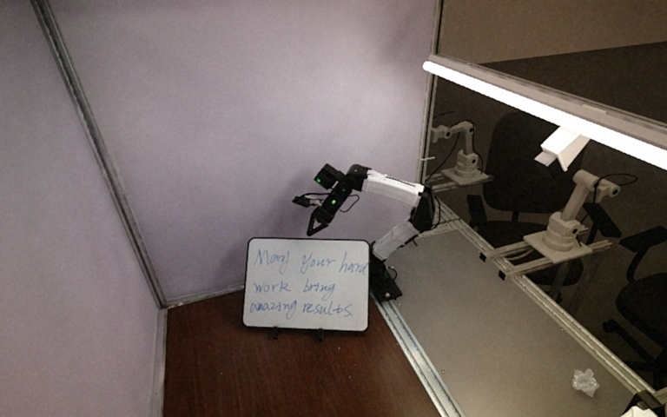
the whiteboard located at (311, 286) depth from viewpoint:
123cm
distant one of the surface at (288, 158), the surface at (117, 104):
The surface at (288, 158)
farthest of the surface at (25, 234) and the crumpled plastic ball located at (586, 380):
The crumpled plastic ball located at (586, 380)
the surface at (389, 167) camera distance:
141cm
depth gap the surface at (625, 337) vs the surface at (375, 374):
84cm
